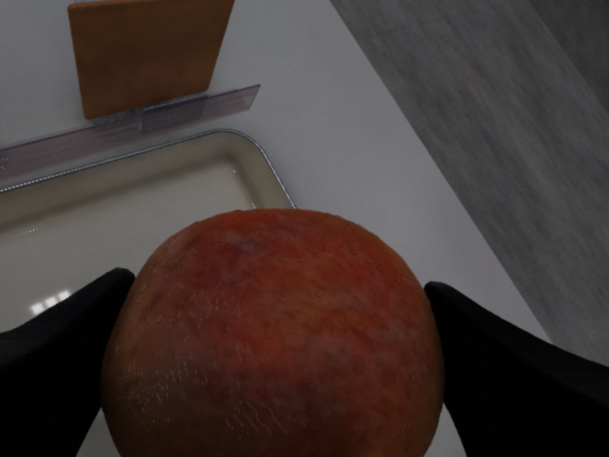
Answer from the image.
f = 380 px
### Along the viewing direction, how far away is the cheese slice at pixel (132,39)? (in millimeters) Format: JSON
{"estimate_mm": 199}

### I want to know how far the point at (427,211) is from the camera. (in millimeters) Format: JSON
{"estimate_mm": 344}

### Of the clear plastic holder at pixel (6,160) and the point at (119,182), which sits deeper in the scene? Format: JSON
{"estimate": "point at (119,182)"}

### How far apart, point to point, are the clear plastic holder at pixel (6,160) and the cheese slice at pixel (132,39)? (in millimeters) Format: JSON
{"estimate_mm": 92}

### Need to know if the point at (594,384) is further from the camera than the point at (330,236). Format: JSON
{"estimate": false}

